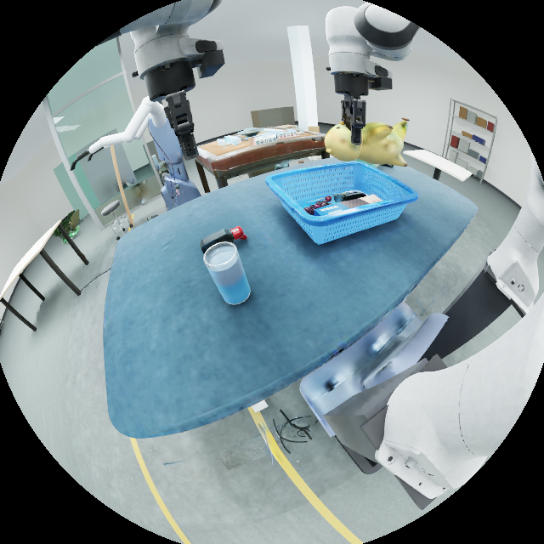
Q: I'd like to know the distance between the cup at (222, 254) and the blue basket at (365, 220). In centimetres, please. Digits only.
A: 31.7
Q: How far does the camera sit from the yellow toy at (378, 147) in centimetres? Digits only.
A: 32.3
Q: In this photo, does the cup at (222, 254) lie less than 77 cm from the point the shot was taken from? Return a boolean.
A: True
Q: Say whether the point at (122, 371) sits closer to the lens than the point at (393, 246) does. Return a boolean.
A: True
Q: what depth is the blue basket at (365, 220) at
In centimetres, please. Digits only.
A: 40.3
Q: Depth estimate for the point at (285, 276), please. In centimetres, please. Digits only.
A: 38.2
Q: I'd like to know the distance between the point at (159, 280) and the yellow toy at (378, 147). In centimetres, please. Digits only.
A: 58.4
